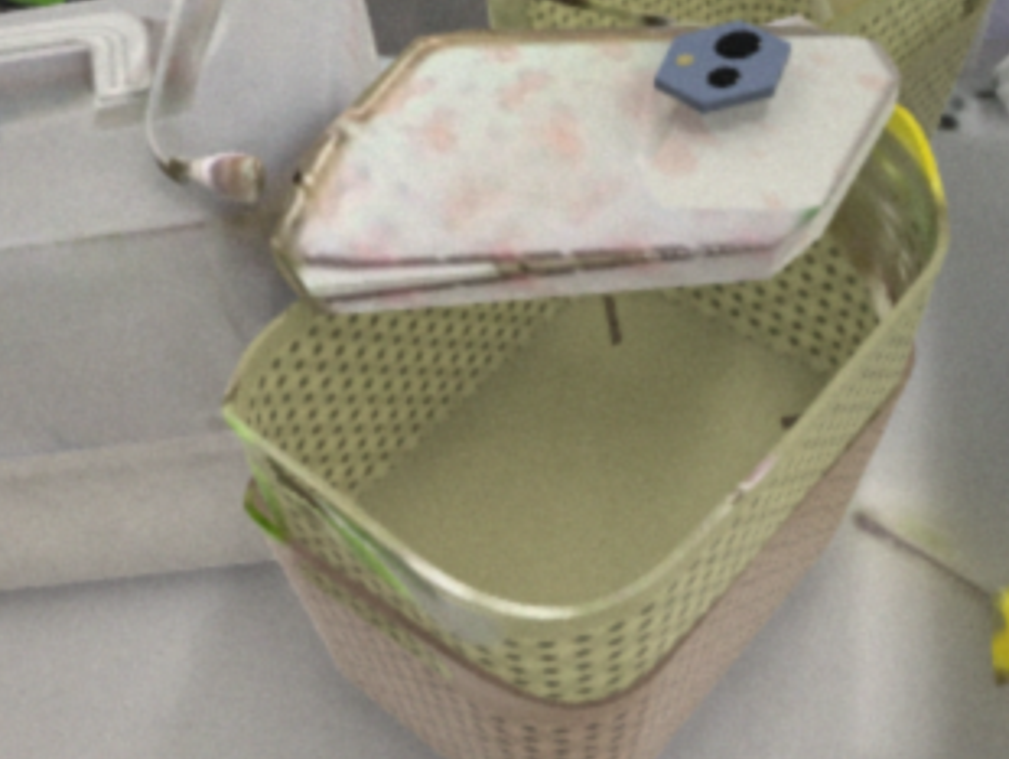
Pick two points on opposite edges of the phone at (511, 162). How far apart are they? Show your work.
Real size ~ 12.8 cm
Edge pixels: (293, 181), (881, 132)
Size in pixels = sqrt((881 - 293)**2 + (181 - 132)**2) = 590 px
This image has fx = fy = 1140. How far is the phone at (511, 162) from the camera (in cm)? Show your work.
Distance = focal length * real size / size in pixels = 1140 * 12.8 / 590 = 24.7 cm
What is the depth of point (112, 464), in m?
0.322
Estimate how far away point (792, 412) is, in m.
0.317
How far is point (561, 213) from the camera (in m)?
0.243
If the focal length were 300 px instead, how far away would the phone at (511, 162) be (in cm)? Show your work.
Distance = focal length * real size / size in pixels = 300 * 12.8 / 590 = 6.5 cm
